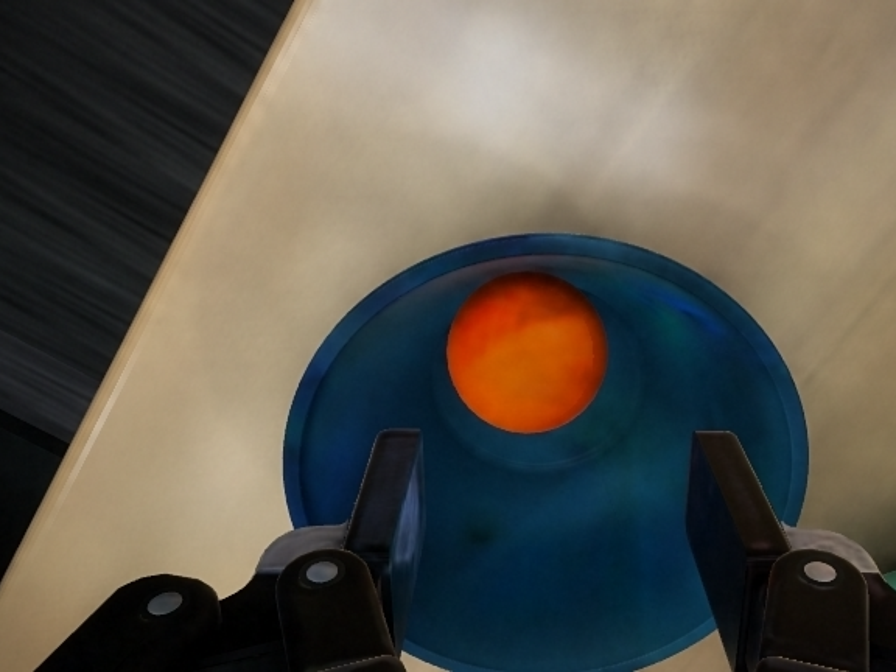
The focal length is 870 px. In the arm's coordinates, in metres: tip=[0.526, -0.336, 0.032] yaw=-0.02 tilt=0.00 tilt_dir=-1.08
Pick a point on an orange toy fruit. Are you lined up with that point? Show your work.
Orange toy fruit: at (531, 343)
Spot straight below the gripper: (549, 383)
Gap right in the picture: about -0.004 m
Gap up in the picture: about 0.009 m
Picture right, in the arm's axes = (cos(yaw), sin(yaw)) = (cos(-0.02), sin(-0.02)) = (1.000, -0.020)
Picture up, in the arm's axes = (-sin(yaw), cos(yaw)) = (0.020, 1.000)
Move = gap right * picture right + gap up * picture up = -0.004 * (1.000, -0.020) + 0.009 * (0.020, 1.000) = (-0.004, 0.009) m
Goal = tip + move = (0.526, -0.336) + (-0.004, 0.009) = (0.522, -0.327) m
Length of the move = sqrt((-0.004)^2 + 0.009^2) = 0.010 m
Lined up (within 0.02 m)? 0.010 < 0.02, so yes
